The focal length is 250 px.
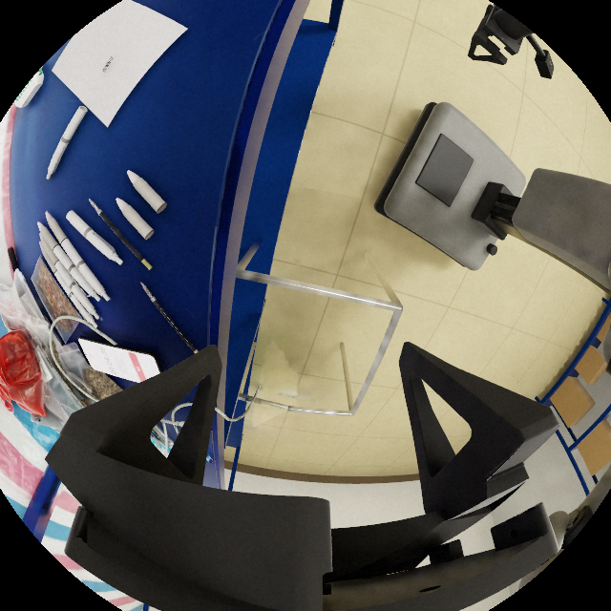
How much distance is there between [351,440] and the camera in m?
1.700

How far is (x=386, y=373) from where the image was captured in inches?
51.34

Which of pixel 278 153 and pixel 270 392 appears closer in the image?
pixel 278 153

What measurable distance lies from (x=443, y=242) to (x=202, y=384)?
33.60 inches

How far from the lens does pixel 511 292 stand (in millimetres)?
1023

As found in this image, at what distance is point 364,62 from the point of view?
561 millimetres

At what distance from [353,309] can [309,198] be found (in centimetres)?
52.3

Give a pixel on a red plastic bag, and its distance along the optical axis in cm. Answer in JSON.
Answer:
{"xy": [33, 364], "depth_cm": 21.1}

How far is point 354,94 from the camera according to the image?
0.639m

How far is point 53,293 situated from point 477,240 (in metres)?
1.119

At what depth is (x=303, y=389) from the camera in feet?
4.496

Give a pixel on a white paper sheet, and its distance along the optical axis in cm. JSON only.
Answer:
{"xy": [105, 115], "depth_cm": 12.3}

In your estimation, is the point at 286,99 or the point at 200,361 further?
the point at 286,99

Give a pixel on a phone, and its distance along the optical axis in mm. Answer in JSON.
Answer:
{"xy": [98, 352], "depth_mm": 263}

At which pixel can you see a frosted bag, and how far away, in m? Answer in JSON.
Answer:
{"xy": [53, 412], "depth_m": 0.256}

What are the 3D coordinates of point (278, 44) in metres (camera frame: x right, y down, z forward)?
(-0.021, -0.203, 0.112)

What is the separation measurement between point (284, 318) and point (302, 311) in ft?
0.287

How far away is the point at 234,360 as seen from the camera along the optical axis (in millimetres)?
1104

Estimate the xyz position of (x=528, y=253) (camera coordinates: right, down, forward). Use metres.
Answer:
(1.185, -0.276, 0.901)

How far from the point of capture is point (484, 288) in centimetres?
101.9

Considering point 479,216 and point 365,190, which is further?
point 365,190
